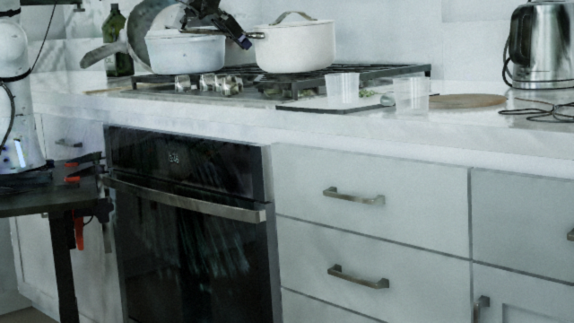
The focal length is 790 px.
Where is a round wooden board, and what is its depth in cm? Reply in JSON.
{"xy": [487, 99], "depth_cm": 155.9}
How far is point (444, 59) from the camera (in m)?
2.105
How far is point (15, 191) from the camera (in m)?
1.973
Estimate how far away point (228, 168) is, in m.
1.870
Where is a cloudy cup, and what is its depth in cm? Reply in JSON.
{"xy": [345, 88], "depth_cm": 154.9}
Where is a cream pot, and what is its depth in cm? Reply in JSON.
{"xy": [276, 47], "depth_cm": 188.2}
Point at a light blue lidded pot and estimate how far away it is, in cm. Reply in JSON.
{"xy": [211, 58], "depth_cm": 232.1}
